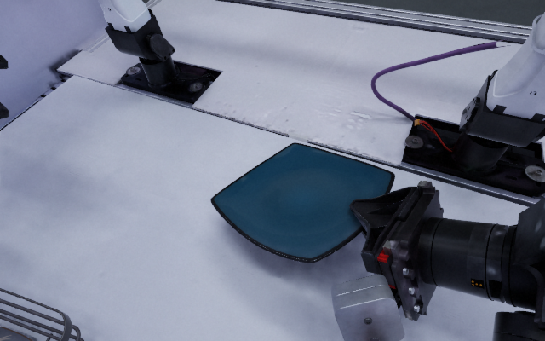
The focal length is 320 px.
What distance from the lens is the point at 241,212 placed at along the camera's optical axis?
0.397 m

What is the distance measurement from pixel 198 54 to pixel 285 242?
58.6cm

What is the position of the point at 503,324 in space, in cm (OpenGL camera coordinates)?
(14.8, -9.8, -20.6)

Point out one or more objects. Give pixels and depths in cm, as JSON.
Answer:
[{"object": "dark square plate", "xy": [312, 203], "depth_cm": 40.0}]

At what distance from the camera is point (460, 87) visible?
0.628 meters

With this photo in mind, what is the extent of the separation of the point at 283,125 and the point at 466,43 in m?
0.469

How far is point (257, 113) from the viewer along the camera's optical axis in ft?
2.049

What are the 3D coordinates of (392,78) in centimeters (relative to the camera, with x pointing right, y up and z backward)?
(24.7, 19.0, -66.1)

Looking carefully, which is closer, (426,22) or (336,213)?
(336,213)

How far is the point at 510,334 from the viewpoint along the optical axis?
0.199 metres

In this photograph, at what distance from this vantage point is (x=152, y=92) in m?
0.704

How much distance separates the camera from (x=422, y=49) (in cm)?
71.6

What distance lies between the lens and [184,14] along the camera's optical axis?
905mm

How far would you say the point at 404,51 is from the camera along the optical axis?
71.6 cm

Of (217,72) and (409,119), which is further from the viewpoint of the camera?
(217,72)

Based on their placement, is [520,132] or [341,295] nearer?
[341,295]

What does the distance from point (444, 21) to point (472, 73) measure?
0.208 m

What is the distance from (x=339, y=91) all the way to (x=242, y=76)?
21.3cm
